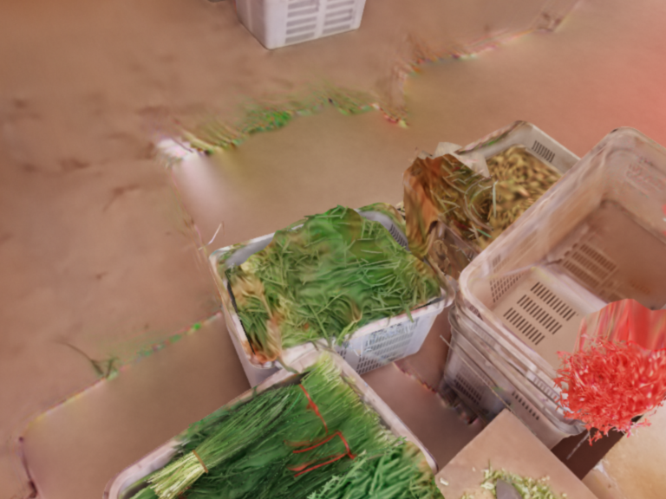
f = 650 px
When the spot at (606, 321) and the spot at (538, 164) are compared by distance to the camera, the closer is the spot at (606, 321).
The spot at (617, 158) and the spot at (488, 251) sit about 0.5 metres from each other.
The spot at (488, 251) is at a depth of 1.8 metres.
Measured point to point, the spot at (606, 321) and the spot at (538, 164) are 1.2 metres apart.
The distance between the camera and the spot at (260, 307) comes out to 1.8 metres.
